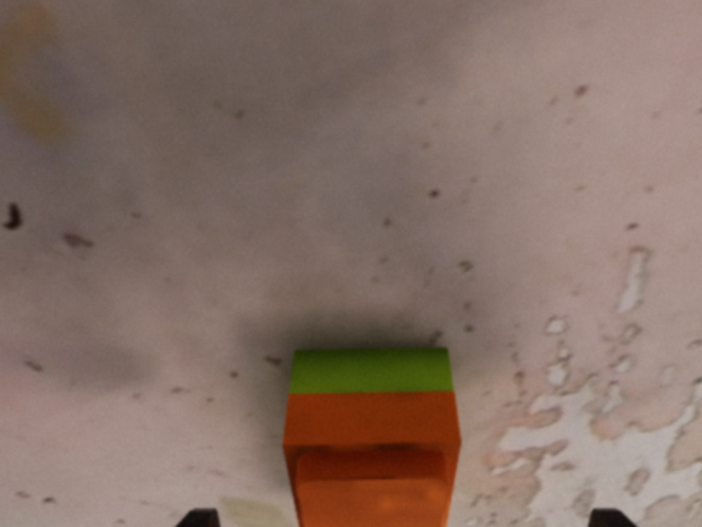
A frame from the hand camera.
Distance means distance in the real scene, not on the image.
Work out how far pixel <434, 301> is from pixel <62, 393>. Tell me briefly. Close to 3in.
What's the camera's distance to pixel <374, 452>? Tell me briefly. Somewhere near 4in.
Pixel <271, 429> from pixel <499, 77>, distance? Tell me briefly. About 4in, straight-line.
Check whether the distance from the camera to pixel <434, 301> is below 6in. Yes.
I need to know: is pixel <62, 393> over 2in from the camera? Yes.
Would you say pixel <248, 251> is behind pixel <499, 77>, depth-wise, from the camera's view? Yes.
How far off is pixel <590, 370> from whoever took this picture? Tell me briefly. Roughly 4in.
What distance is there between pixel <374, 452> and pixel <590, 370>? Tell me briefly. I'd say 2in.
